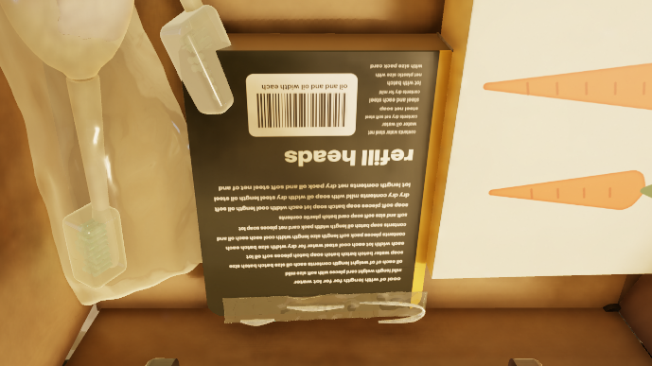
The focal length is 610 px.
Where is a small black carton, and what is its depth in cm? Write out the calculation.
Pixel: (299, 165)
Opposite edges: (317, 34), (318, 318)
Span in pixels = sqrt((318 - 317)**2 + (318 - 34)**2) = 284 px
Actual span ~ 10.3 cm
Depth = focal length * actual span / span in pixels = 610 * 10.3 / 284 = 22.1 cm
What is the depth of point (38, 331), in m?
0.207
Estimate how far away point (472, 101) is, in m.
0.182
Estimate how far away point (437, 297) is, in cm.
26.5
